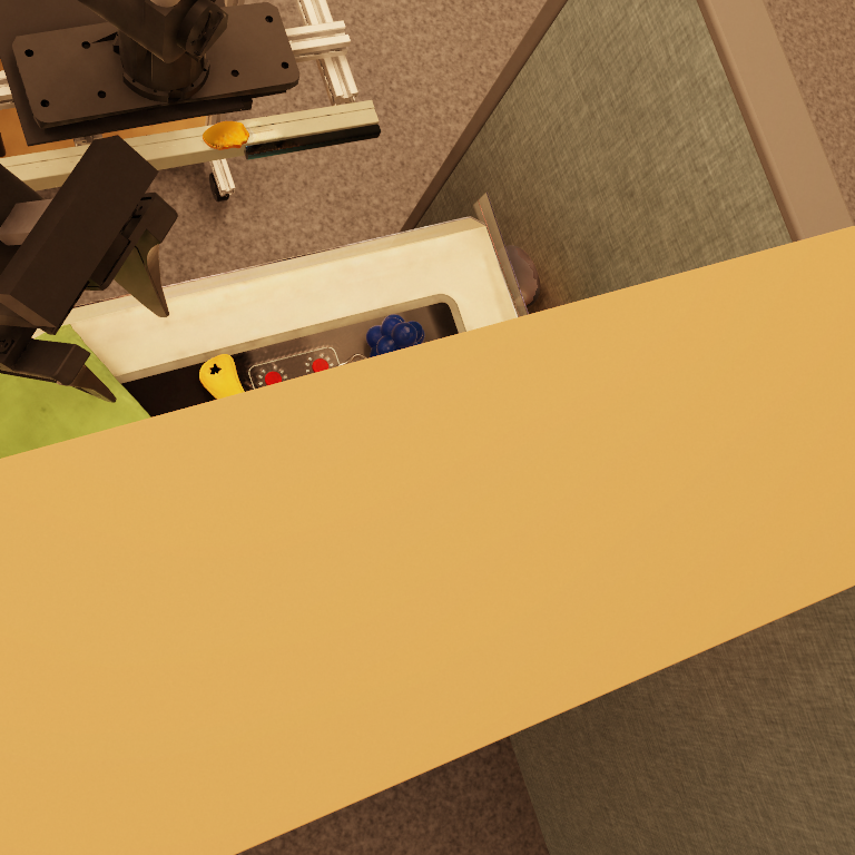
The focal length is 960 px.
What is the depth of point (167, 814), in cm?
23.9
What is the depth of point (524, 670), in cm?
27.2
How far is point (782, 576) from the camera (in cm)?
30.1
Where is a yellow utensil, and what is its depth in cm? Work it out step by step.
Pixel: (229, 377)
Opposite edges: (201, 384), (236, 371)
Size in the image = √((236 − 201)² + (384 − 371)²) = 37 px
Real size ≈ 2.6 cm
Depth = focal length × real size ÷ size in the image = 960 × 2.6 ÷ 37 = 67.5 cm
